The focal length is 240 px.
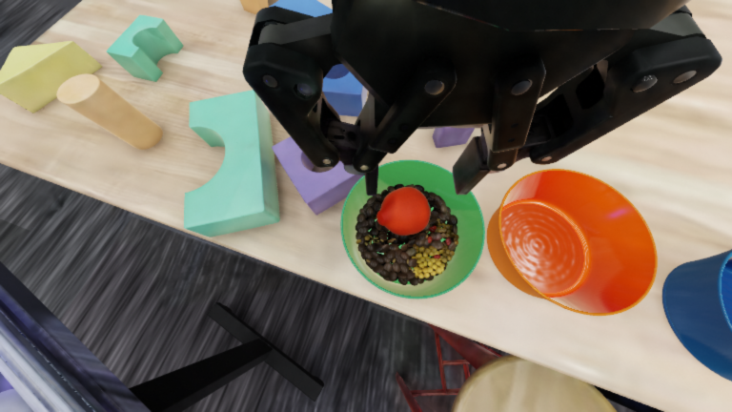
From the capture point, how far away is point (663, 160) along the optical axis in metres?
0.269

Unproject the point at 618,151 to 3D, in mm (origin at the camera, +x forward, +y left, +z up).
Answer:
(275, -293, 64)

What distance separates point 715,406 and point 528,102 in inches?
12.73

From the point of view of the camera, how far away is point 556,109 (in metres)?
0.114

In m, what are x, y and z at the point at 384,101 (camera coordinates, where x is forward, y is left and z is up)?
(0.083, -0.007, 0.037)

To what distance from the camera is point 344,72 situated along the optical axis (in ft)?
1.006

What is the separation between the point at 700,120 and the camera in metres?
0.287

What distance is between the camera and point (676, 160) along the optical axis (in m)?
0.269

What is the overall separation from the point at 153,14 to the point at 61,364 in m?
0.522

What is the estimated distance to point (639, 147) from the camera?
27.6 centimetres

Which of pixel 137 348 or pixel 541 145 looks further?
pixel 137 348

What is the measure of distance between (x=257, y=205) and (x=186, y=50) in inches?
12.41

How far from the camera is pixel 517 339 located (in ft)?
0.693

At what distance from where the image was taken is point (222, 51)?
35.1 centimetres

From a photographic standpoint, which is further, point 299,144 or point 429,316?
point 429,316

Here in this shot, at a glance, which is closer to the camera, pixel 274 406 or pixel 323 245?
pixel 323 245

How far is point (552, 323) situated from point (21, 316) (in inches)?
25.95
